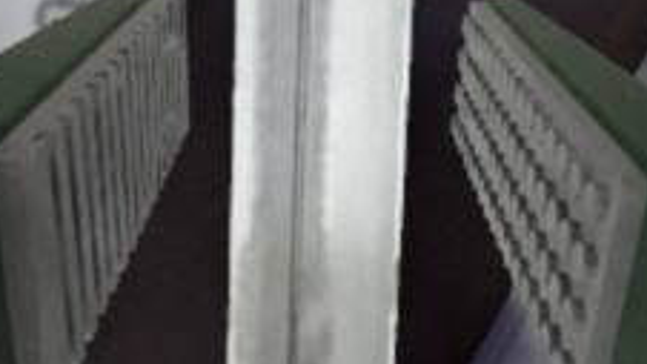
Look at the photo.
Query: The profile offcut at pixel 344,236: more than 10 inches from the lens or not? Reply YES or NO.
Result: NO
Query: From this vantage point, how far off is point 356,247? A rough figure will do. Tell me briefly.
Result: 6 inches or so.
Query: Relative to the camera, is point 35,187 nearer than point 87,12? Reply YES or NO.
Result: YES
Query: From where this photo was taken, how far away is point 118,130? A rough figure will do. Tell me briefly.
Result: About 3 inches.
